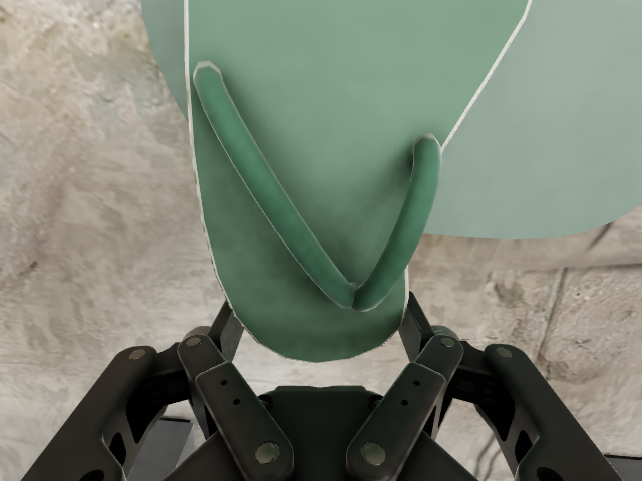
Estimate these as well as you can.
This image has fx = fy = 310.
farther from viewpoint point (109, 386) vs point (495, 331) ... point (495, 331)
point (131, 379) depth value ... 10.1 centimeters
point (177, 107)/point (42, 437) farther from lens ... point (42, 437)
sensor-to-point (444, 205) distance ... 23.7 centimeters
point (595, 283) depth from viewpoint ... 31.5 centimeters
